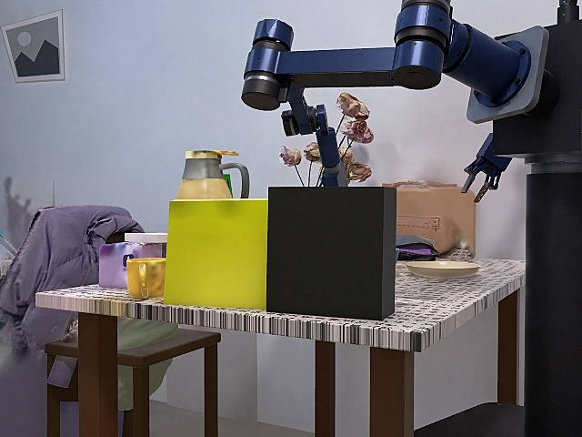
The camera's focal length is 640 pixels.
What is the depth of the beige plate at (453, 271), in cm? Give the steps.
True span ≈ 17.5 cm
Edge pixels: (408, 269), (478, 269)
Span in pixels = 478 - 408 = 70 px
Distance from the camera = focal length × true span / span in pixels = 640 × 17.5 / 70 = 160.0 cm
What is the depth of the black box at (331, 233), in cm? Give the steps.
True span ≈ 21.8 cm
Edge pixels: (330, 316), (332, 186)
Span in pixels = √((332 - 330)² + (316 - 186)²) = 130 px
Distance from the camera = focal length × true span / span in pixels = 640 × 21.8 / 130 = 107.3 cm
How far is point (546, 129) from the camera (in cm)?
124.0
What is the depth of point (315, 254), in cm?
109.0
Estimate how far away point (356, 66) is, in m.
1.113
